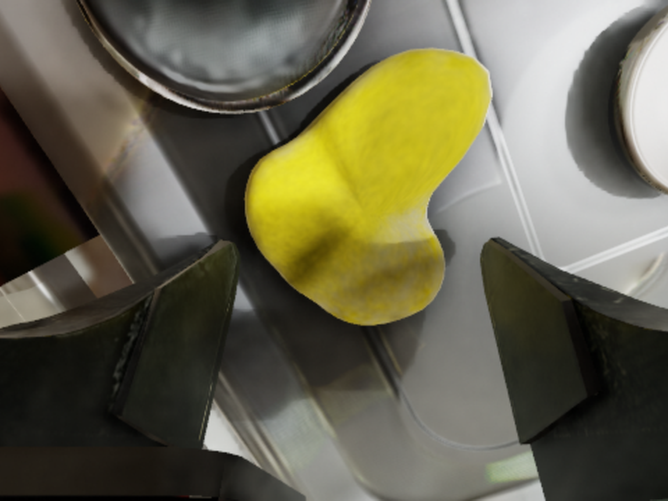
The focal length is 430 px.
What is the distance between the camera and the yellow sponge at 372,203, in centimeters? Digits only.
14.6
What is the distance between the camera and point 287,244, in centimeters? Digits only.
14.6
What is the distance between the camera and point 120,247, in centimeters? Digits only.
16.1
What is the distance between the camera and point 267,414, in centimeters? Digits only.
18.5
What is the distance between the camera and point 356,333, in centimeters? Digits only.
17.9
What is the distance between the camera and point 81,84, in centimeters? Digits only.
14.7
